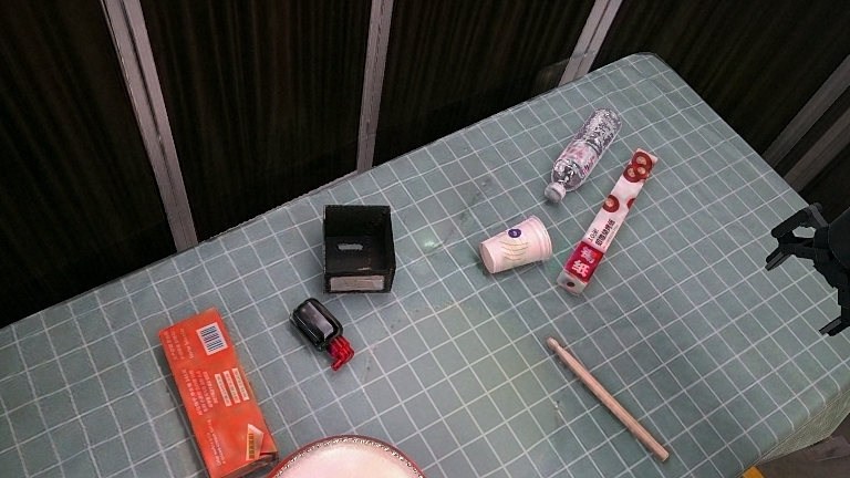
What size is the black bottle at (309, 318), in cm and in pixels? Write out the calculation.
Actual span ≈ 7.2 cm
Endpoints: (297, 306), (331, 340)
Span in pixels = √((331 − 297)² + (340 − 306)²) = 48 px
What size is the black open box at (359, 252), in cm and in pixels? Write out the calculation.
Actual span ≈ 13.6 cm
Endpoints: (359, 204), (359, 293)
Span in pixels = 293 − 204 = 89 px
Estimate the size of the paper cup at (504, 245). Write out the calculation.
Actual span ≈ 11.5 cm
Endpoints: (480, 252), (548, 235)
Span in pixels = √((548 − 480)² + (252 − 235)²) = 70 px
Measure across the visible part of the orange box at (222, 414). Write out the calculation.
Actual span ≈ 23.1 cm
Endpoints: (182, 321), (248, 472)
Span in pixels = √((248 − 182)² + (472 − 321)²) = 165 px
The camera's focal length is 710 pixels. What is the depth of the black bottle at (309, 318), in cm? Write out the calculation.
Distance = focal length × actual span / span in pixels = 710 × 7.2 / 48 = 106.5 cm
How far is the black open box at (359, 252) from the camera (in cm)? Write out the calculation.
Distance = focal length × actual span / span in pixels = 710 × 13.6 / 89 = 108.5 cm
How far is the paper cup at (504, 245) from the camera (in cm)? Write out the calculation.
Distance = focal length × actual span / span in pixels = 710 × 11.5 / 70 = 116.6 cm
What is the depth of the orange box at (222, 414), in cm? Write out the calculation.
Distance = focal length × actual span / span in pixels = 710 × 23.1 / 165 = 99.4 cm
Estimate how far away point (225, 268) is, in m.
1.096
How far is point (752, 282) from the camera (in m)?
1.205
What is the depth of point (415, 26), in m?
1.594
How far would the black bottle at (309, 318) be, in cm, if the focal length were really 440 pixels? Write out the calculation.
Distance = focal length × actual span / span in pixels = 440 × 7.2 / 48 = 66.0 cm
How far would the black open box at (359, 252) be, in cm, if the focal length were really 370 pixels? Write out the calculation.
Distance = focal length × actual span / span in pixels = 370 × 13.6 / 89 = 56.5 cm
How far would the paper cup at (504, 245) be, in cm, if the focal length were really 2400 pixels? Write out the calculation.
Distance = focal length × actual span / span in pixels = 2400 × 11.5 / 70 = 394.3 cm
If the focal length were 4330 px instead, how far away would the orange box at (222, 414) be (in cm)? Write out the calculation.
Distance = focal length × actual span / span in pixels = 4330 × 23.1 / 165 = 606.2 cm
